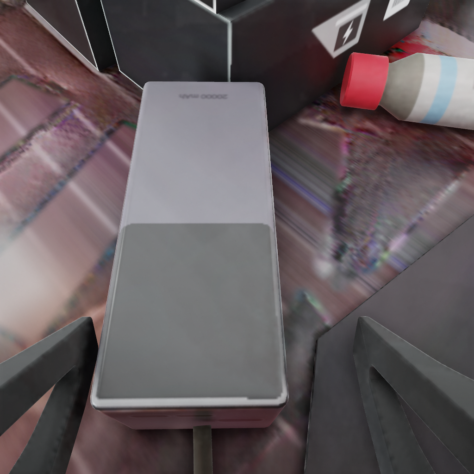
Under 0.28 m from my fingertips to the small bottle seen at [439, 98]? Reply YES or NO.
YES
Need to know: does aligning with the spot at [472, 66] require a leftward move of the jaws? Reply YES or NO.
NO
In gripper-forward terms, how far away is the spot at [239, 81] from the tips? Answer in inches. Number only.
3.6
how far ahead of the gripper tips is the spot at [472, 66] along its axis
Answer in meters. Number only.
0.123
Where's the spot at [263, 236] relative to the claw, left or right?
right
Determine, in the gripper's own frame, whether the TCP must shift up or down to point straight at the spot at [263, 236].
up
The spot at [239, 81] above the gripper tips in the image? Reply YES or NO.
YES
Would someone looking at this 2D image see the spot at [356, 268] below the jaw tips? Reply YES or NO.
NO
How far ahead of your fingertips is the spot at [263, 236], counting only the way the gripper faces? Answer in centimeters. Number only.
1.7
